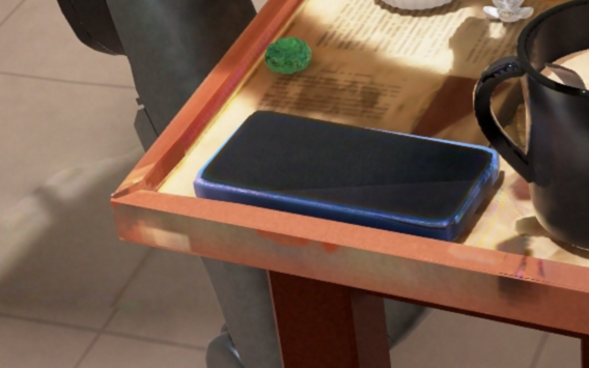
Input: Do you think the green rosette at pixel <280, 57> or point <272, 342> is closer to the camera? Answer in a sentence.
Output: It looks like the green rosette at pixel <280, 57> is nearer.
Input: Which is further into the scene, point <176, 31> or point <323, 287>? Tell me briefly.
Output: Looks like point <176, 31>.
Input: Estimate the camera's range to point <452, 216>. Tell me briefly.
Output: About 79cm from the camera.
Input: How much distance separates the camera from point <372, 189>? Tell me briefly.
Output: Roughly 81cm.
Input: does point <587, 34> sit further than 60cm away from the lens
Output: Yes.
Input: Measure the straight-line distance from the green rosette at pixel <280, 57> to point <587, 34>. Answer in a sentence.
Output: I'd say 20cm.
